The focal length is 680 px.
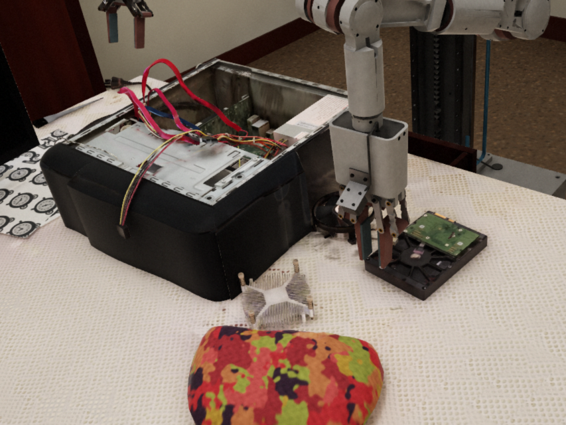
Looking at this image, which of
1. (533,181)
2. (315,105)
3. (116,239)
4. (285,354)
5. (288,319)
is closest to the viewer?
(285,354)

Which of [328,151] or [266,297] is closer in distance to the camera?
[266,297]

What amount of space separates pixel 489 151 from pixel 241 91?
1.58 m

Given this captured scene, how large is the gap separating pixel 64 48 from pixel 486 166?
1343mm

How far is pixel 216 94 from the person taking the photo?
4.291ft

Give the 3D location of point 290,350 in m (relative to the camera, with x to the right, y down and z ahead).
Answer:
(0.008, 0.153, 0.759)

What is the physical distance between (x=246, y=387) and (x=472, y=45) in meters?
1.20

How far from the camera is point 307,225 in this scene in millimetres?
1016

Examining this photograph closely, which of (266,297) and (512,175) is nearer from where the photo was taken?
(266,297)

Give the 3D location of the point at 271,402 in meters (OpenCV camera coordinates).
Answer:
(-0.012, 0.202, 0.725)

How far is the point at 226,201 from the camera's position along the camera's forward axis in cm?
88.4

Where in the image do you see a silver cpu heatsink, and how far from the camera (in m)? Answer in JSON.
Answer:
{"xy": [281, 304], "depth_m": 0.881}

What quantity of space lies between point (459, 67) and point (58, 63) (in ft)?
4.18

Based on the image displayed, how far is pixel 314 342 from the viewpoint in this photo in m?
0.76

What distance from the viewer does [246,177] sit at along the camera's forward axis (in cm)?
92.8

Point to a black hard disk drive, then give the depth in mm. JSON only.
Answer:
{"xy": [419, 250], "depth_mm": 935}

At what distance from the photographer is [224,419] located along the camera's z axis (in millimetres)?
730

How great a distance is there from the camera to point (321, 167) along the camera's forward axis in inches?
41.02

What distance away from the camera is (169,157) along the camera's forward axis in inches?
40.19
